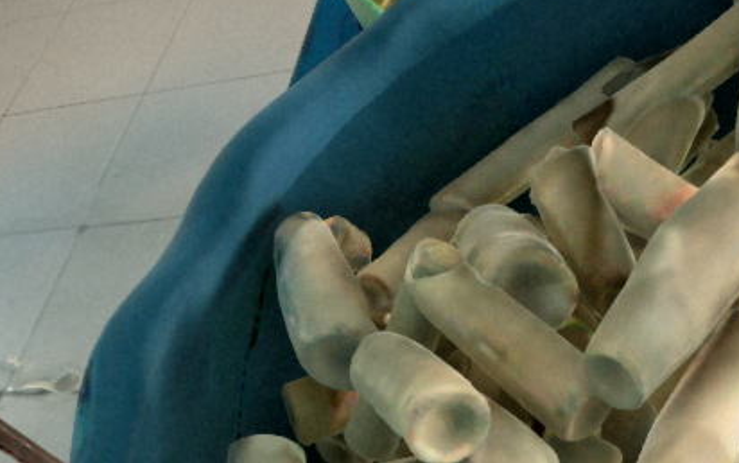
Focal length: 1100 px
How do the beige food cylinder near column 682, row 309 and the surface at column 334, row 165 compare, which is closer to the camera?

beige food cylinder near column 682, row 309

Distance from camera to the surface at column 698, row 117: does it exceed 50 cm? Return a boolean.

False

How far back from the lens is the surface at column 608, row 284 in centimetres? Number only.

16.1

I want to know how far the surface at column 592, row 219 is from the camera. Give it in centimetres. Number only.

16.4

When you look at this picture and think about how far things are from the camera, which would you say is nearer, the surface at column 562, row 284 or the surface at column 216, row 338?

surface at column 562, row 284

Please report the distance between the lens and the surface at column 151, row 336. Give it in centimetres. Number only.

17.6

